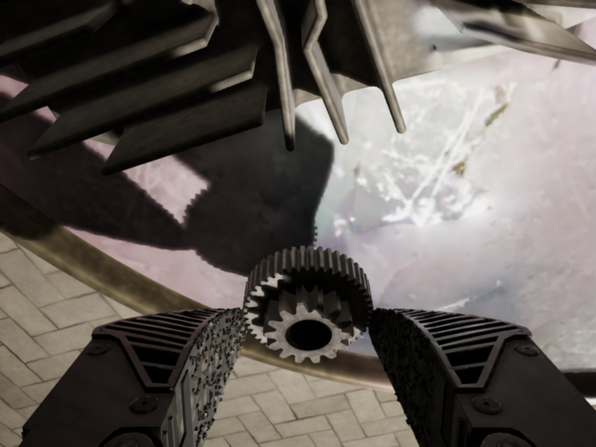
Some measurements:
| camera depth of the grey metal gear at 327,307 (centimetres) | 14.6 |
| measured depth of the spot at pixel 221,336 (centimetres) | 13.4 |
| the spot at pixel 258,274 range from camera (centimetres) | 15.2 |
